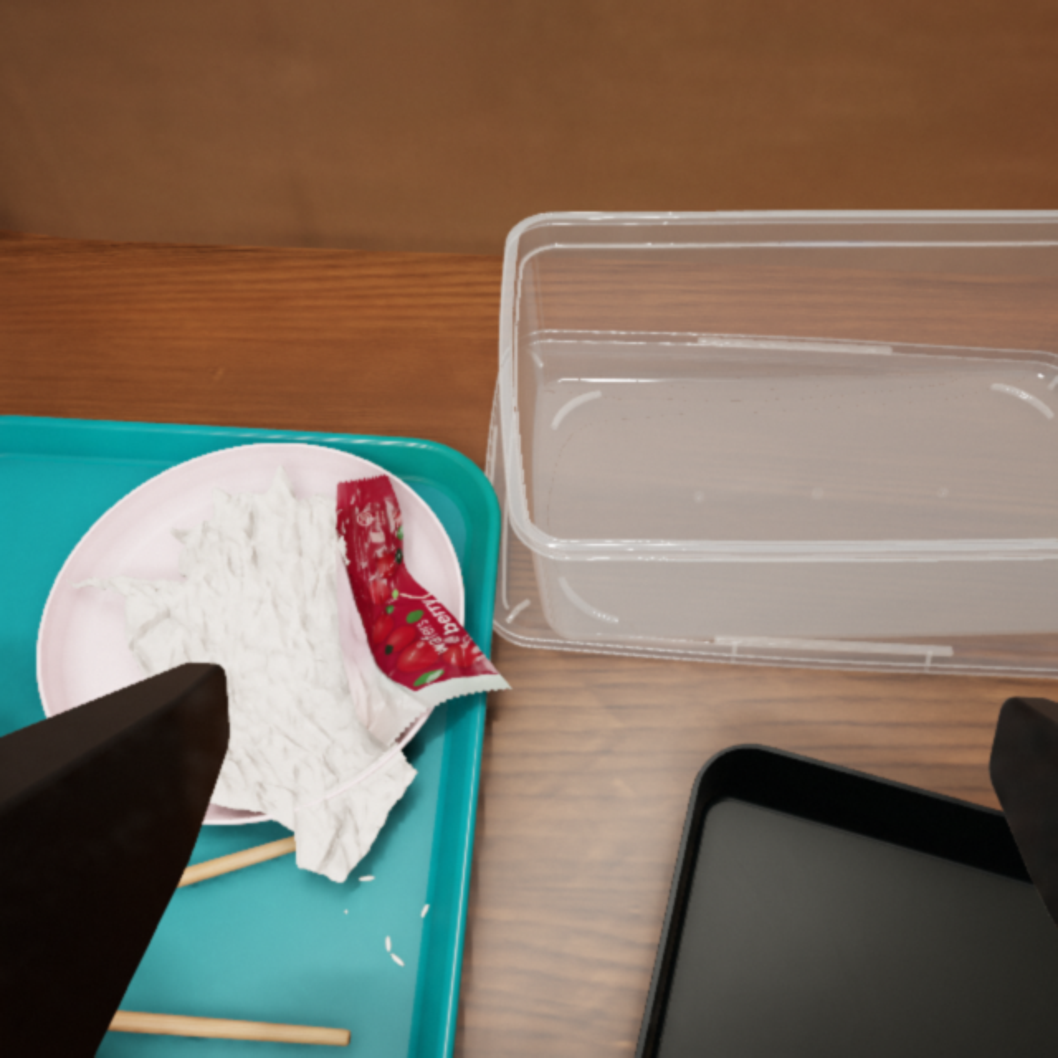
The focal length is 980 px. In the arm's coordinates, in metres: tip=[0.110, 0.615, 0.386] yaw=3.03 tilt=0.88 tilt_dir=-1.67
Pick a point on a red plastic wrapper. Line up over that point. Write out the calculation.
Red plastic wrapper: pixel (389, 609)
Where the gripper would land: (546, 1017)
Offset right in the image ≈ -0.075 m
Offset up in the image ≈ 0.160 m
Image right, in the arm's axes = (cos(yaw), sin(yaw)) = (cos(3.03), sin(3.03)) = (-0.994, 0.111)
Image up, in the arm's axes = (-sin(yaw), cos(yaw)) = (-0.111, -0.994)
Move = offset right × image right + offset up × image up = -0.075 × (-0.994, 0.111) + 0.160 × (-0.111, -0.994) = (0.057, -0.167) m
Target = tip + move = (0.110, 0.615) + (0.057, -0.167) = (0.167, 0.448) m
Length of the move = √(0.057² + (-0.167)²) = 0.176 m
Lined up to begin with (within 0.02 m)? 0.176 ≥ 0.02, so no
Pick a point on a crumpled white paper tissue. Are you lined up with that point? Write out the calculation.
Crumpled white paper tissue: pixel (258, 614)
Where the gripper would land: (546, 1017)
Offset right in the image ≈ -0.131 m
Offset up in the image ≈ 0.150 m
Image right, in the arm's axes = (cos(yaw), sin(yaw)) = (cos(3.03), sin(3.03)) = (-0.994, 0.111)
Image up, in the arm's axes = (-sin(yaw), cos(yaw)) = (-0.111, -0.994)
Move = offset right × image right + offset up × image up = -0.131 × (-0.994, 0.111) + 0.150 × (-0.111, -0.994) = (0.114, -0.164) m
Target = tip + move = (0.110, 0.615) + (0.114, -0.164) = (0.224, 0.451) m
Length of the move = √(0.114² + (-0.164)²) = 0.200 m
Lined up (within 0.02 m)? 0.200 ≥ 0.02, so no
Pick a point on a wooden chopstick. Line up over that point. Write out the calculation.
Wooden chopstick: pixel (341, 1037)
Where the gripper would land: (546, 1017)
Offset right in the image ≈ -0.075 m
Offset up in the image ≈ -0.010 m
Image right, in the arm's axes = (cos(yaw), sin(yaw)) = (cos(3.03), sin(3.03)) = (-0.994, 0.111)
Image up, in the arm's axes = (-sin(yaw), cos(yaw)) = (-0.111, -0.994)
Move = offset right × image right + offset up × image up = -0.075 × (-0.994, 0.111) + (-0.010) × (-0.111, -0.994) = (0.076, 0.002) m
Target = tip + move = (0.110, 0.615) + (0.076, 0.002) = (0.186, 0.617) m
Length of the move = √(0.076² + 0.002²) = 0.076 m
Lined up to begin with (within 0.02 m)? 0.076 ≥ 0.02, so no
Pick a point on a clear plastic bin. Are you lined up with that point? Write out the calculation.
Clear plastic bin: pixel (718, 481)
Where the gripper would land: (546, 1017)
Offset right in the image ≈ 0.079 m
Offset up in the image ≈ 0.244 m
Image right, in the arm's axes = (cos(yaw), sin(yaw)) = (cos(3.03), sin(3.03)) = (-0.994, 0.111)
Image up, in the arm's axes = (-sin(yaw), cos(yaw)) = (-0.111, -0.994)
Move = offset right × image right + offset up × image up = 0.079 × (-0.994, 0.111) + 0.244 × (-0.111, -0.994) = (-0.106, -0.234) m
Target = tip + move = (0.110, 0.615) + (-0.106, -0.234) = (0.004, 0.381) m
Length of the move = √((-0.106)² + (-0.234)²) = 0.257 m
Lined up (within 0.02 m)? 0.257 ≥ 0.02, so no
